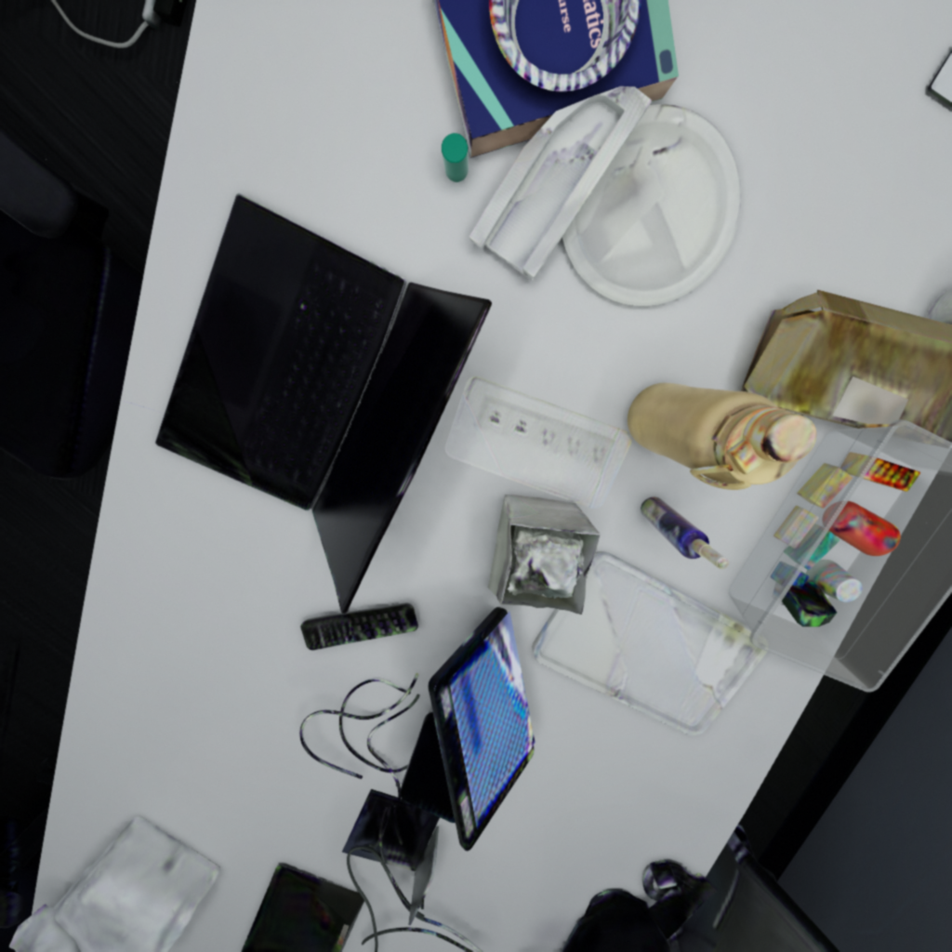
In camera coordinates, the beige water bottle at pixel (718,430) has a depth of 41.9 cm.
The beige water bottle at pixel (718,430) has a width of 9.2 cm.
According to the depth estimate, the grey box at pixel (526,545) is 53.7 cm from the camera.
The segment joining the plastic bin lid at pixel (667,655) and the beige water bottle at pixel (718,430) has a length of 45.3 cm.
